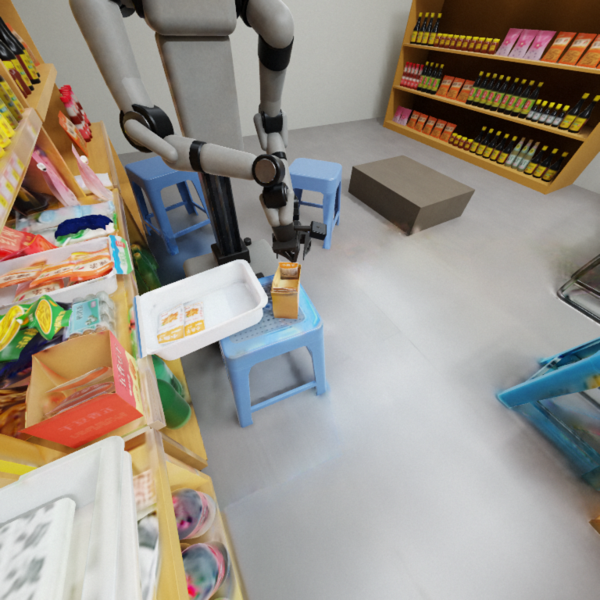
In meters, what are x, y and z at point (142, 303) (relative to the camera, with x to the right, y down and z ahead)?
(-0.442, 0.010, 0.710)

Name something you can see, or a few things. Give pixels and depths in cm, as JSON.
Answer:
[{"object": "bright blue stool", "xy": [548, 387], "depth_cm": 90.6}, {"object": "white plastic tray", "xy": [225, 301], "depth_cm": 78.1}, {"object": "light blue plastic stool", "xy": [266, 340], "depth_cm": 70.7}]

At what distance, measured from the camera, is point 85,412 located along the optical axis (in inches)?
17.46

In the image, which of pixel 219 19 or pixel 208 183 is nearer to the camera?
pixel 219 19

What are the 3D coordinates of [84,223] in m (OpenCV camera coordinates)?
(-0.785, -0.278, 0.924)

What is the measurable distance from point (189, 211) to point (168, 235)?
478mm

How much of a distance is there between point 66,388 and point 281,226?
1.804ft

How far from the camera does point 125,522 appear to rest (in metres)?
0.349

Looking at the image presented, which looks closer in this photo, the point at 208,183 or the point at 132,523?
the point at 132,523

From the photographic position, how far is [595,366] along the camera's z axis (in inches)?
30.74

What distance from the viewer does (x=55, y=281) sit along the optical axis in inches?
29.51

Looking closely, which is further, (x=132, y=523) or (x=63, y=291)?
(x=63, y=291)

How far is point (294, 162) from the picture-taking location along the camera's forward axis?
1562 mm

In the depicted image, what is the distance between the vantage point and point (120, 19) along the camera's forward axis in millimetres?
467

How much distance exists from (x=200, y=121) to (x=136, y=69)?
0.208 m

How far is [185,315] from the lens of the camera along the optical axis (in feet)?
2.448

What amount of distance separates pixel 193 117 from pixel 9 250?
68.7 centimetres

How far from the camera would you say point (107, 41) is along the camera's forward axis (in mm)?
461
